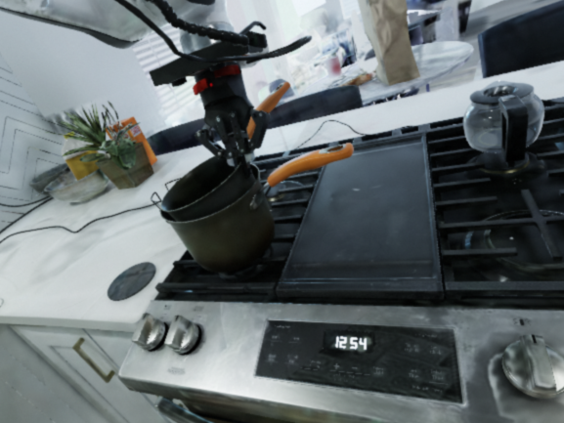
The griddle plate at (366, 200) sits 0.646 metres from the camera.
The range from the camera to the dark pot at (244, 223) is 0.546 metres.
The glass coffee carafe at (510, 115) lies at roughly 0.535 metres from the camera.
